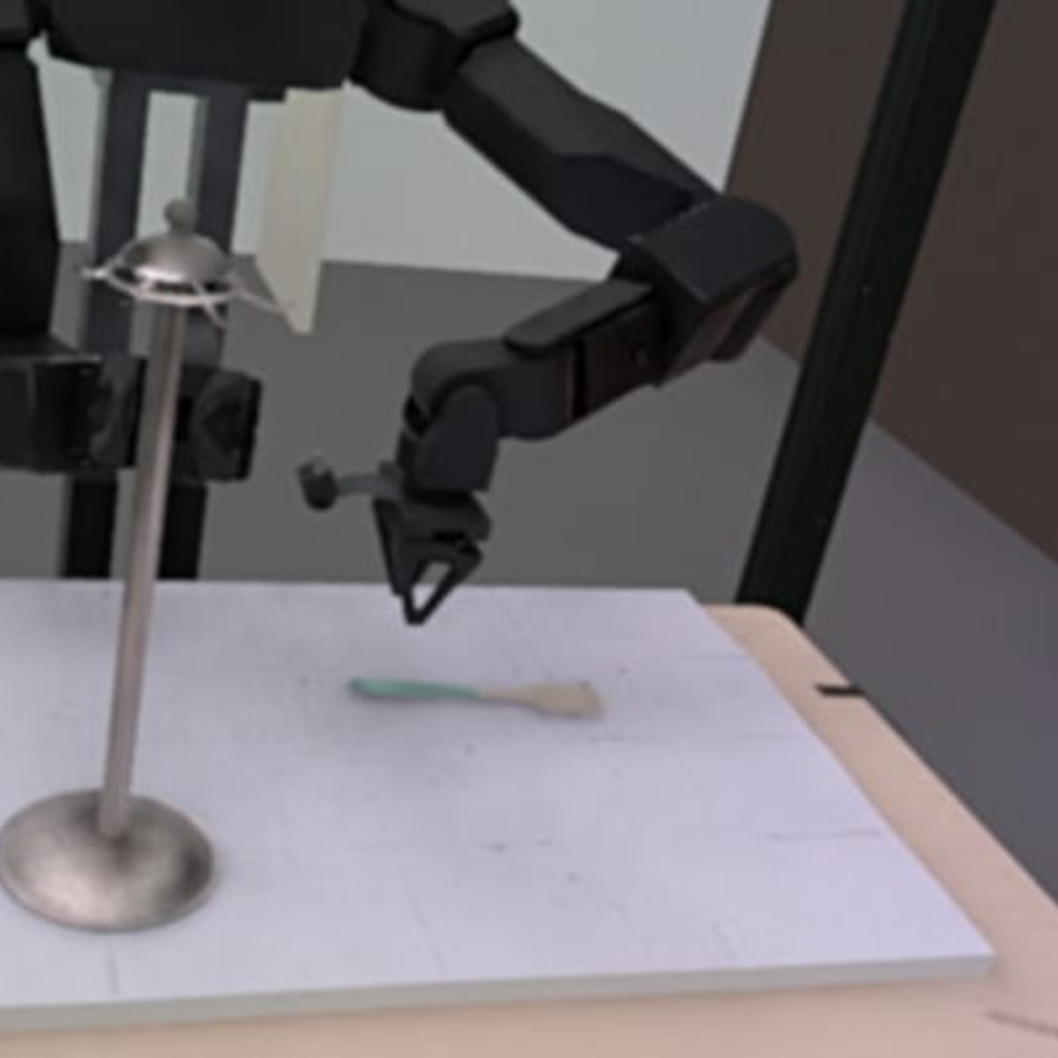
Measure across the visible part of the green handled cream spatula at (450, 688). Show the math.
True span: about 20.6 cm
Edge pixels: (349, 681), (599, 700)
Span in pixels = sqrt((599 - 349)^2 + (700 - 681)^2) = 251 px
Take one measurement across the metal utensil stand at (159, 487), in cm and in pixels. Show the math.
True span: about 43.5 cm
Edge pixels: (97, 930), (198, 216)
Span in pixels = sqrt((198 - 97)^2 + (930 - 216)^2) = 721 px
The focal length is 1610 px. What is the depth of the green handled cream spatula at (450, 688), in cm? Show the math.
Depth = focal length * true span / span in pixels = 1610 * 20.6 / 251 = 132.1 cm
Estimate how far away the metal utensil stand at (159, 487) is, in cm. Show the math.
Depth = focal length * true span / span in pixels = 1610 * 43.5 / 721 = 97.1 cm
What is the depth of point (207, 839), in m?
1.066
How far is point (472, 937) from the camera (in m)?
1.021
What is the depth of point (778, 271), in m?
1.280
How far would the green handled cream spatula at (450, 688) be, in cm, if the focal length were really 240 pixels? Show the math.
Depth = focal length * true span / span in pixels = 240 * 20.6 / 251 = 19.7 cm
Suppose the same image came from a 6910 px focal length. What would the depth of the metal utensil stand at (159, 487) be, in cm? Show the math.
Depth = focal length * true span / span in pixels = 6910 * 43.5 / 721 = 416.9 cm
